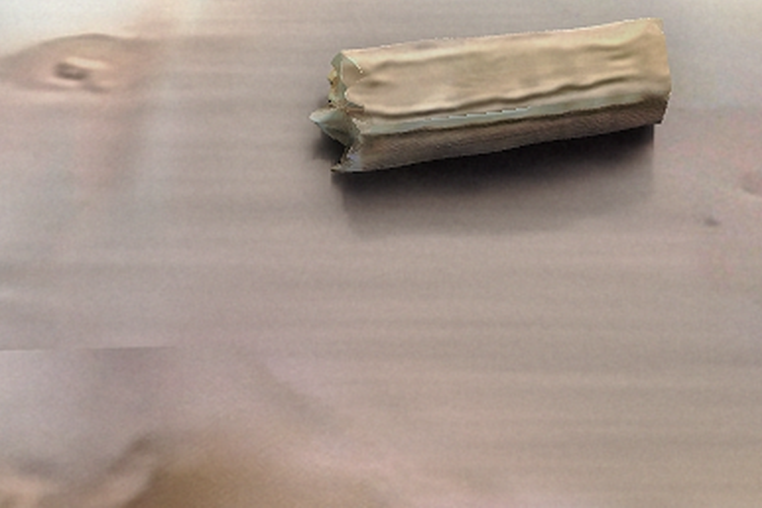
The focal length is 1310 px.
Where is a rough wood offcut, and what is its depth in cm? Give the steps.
Location: (455, 99)
Endpoints: (309, 117), (669, 68)
Apparent size = √((669 − 309)² + (117 − 68)²) = 363 px
True size ≈ 6.1 cm
Depth = focal length × true size ÷ apparent size = 1310 × 6.1 ÷ 363 = 22.0 cm
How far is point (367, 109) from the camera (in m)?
0.21
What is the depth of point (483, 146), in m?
0.22
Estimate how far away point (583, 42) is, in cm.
22.5
